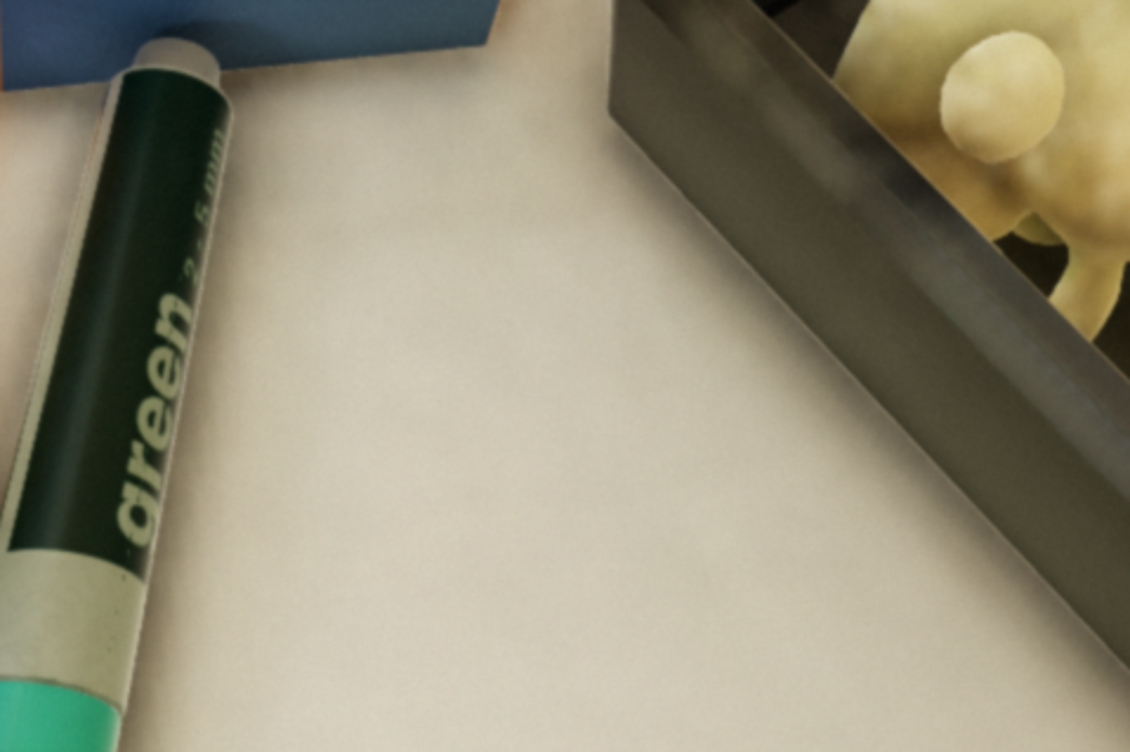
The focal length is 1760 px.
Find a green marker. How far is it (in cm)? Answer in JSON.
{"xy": [145, 149], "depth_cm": 21.8}
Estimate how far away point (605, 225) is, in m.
0.249
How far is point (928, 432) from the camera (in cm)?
23.3
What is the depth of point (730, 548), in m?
0.227
